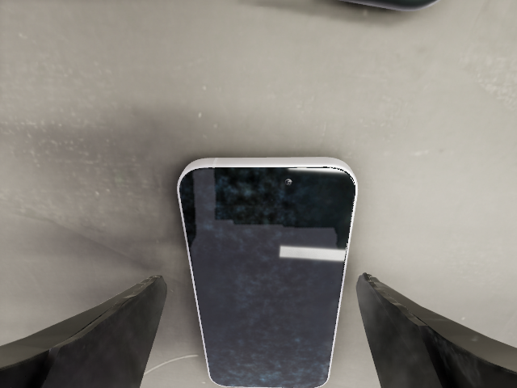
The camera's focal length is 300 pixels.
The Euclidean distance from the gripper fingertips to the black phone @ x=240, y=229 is 22 millimetres.
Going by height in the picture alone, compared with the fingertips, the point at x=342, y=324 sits lower.
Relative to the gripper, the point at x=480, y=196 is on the right.
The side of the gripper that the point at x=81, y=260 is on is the left.
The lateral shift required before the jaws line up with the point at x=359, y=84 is 37 millimetres to the right.
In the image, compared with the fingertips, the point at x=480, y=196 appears higher.
